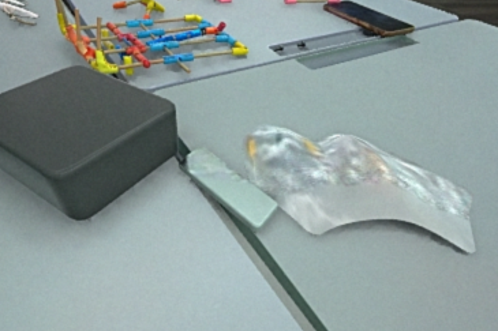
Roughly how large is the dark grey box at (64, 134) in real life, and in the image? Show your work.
Real size ≈ 12.1 cm
Edges: (10, 175), (132, 85)
Apparent size = sqrt((132 - 10)^2 + (175 - 85)^2) = 152 px
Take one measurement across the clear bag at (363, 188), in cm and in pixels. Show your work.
Real size ≈ 19.9 cm
Edges: (245, 173), (471, 202)
Apparent size = sqrt((471 - 245)^2 + (202 - 173)^2) = 228 px
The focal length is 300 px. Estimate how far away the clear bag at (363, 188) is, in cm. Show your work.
Depth = focal length * real size / apparent size = 300 * 19.9 / 228 = 26.2 cm
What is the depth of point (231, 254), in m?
0.213
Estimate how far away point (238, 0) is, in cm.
61.2
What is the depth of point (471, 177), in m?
0.282
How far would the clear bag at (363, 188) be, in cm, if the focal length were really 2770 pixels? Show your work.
Depth = focal length * real size / apparent size = 2770 * 19.9 / 228 = 241.8 cm
